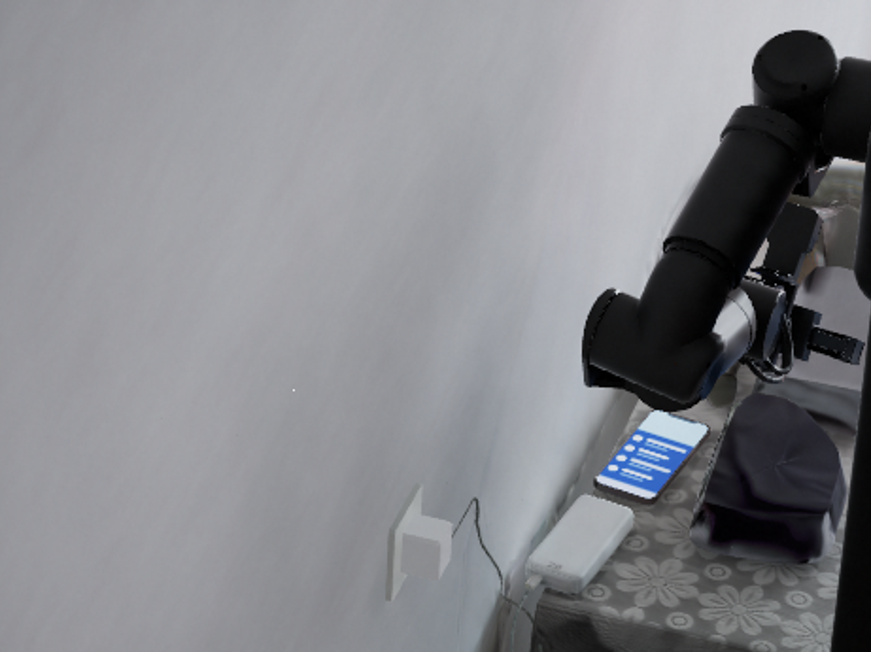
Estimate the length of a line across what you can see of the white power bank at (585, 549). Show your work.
Physical size: about 7.1 cm
Edges: (555, 525), (604, 564)
Apparent size = sqrt((604 - 555)^2 + (564 - 525)^2) = 63 px
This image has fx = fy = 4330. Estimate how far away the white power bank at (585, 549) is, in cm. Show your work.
Depth = focal length * physical size / apparent size = 4330 * 7.1 / 63 = 488.0 cm
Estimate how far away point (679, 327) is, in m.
4.142
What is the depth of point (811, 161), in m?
4.243
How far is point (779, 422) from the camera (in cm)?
485.3
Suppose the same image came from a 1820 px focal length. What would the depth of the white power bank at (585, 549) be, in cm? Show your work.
Depth = focal length * physical size / apparent size = 1820 * 7.1 / 63 = 205.1 cm
